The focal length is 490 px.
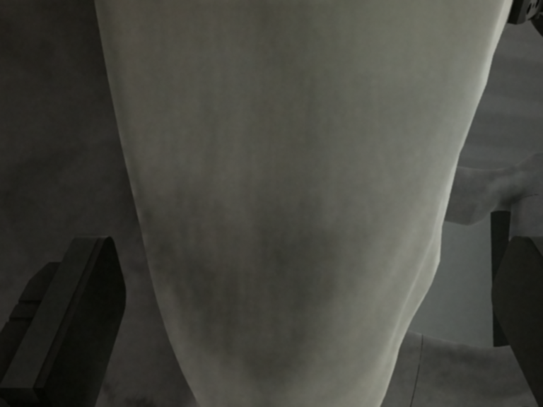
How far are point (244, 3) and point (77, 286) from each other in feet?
0.187

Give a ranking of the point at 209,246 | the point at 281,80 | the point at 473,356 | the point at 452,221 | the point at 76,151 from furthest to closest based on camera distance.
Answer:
the point at 452,221 > the point at 473,356 > the point at 76,151 > the point at 209,246 > the point at 281,80

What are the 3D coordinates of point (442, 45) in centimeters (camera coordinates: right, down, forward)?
(3.1, -2.9, 8.8)

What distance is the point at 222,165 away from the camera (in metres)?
0.085

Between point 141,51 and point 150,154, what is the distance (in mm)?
20

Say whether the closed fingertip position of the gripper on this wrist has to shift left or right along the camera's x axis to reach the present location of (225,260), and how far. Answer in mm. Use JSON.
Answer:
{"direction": "left", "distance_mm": 18}

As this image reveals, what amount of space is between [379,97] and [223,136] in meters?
0.028

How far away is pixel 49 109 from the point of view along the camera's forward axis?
117 mm

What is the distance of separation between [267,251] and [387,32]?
46 mm

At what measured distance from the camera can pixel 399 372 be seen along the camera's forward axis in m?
0.576

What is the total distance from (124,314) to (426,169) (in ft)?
0.383

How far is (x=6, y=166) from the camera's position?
0.108 metres

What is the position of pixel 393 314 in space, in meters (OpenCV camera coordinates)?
(0.038, 0.034, 0.150)

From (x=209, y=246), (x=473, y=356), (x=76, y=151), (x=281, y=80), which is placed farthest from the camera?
(x=473, y=356)

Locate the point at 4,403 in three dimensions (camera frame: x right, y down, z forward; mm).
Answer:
(-38, 28, 69)

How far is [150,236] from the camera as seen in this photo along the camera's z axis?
0.113 m

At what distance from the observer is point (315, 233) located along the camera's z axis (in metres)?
0.096

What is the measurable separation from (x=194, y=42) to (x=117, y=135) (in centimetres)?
8.1

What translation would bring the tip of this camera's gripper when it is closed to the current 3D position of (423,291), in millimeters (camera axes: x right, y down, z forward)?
(51, 24, 79)

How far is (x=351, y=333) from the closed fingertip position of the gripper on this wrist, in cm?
3.1

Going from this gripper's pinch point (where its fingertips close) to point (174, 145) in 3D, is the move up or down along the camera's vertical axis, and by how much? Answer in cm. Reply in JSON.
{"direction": "up", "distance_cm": 2.1}

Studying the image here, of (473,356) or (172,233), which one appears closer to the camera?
(172,233)

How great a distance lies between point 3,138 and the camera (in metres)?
0.106

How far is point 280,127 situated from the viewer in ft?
0.263

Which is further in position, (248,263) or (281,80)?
(248,263)

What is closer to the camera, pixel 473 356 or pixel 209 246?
pixel 209 246

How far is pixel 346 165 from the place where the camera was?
0.089 m
